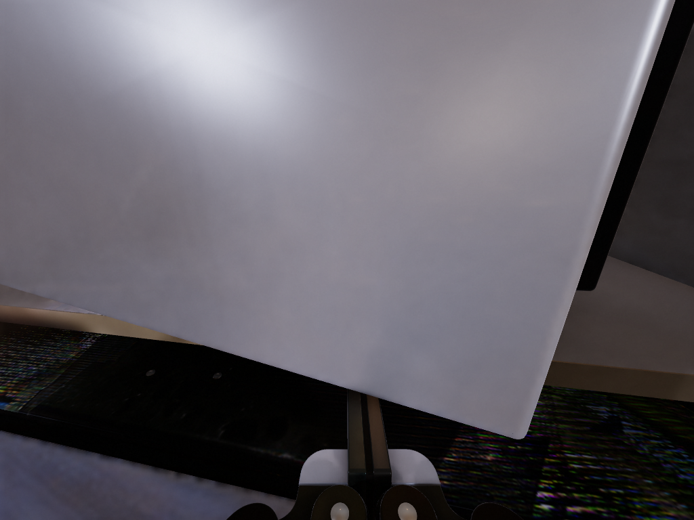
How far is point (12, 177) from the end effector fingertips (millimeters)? 193 millimeters
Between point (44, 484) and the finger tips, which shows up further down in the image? point (44, 484)
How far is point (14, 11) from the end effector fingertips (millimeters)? 187 millimeters
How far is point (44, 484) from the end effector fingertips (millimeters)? 198 millimeters
